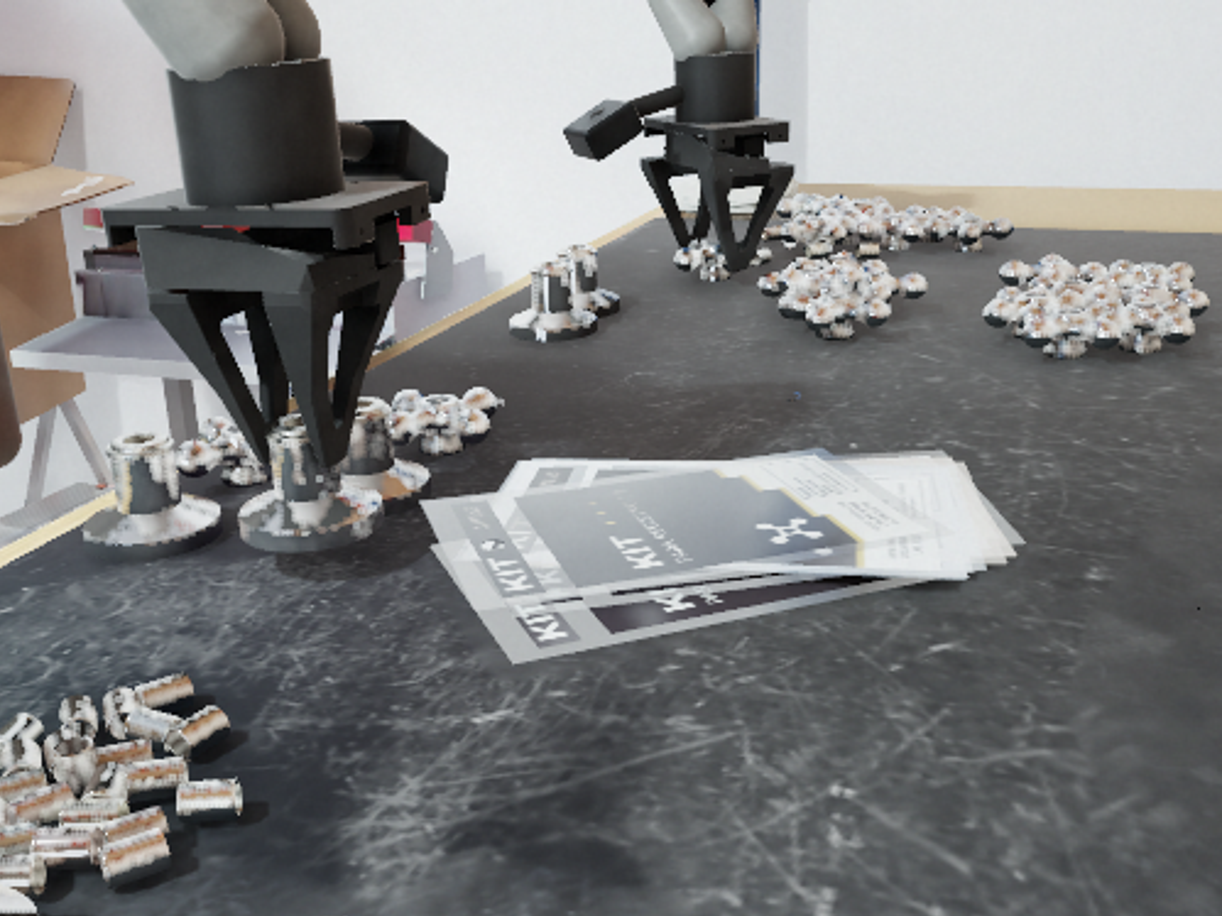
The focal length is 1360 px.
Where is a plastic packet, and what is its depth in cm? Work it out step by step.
Position in the image: (691, 530)
Edge pixels: (448, 556), (896, 496)
Apparent span = √((896 − 448)² + (556 − 496)²) = 452 px
Real span ≈ 18.3 cm
Distance from the camera = focal length × real span ÷ apparent span = 1360 × 18.3 ÷ 452 = 55.1 cm
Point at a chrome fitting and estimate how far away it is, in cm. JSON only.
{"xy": [265, 522], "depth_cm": 51.8}
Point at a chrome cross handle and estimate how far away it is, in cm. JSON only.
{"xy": [410, 420], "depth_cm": 64.1}
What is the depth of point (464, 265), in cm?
169.7
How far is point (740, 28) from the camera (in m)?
0.929
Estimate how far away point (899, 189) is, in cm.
137.8
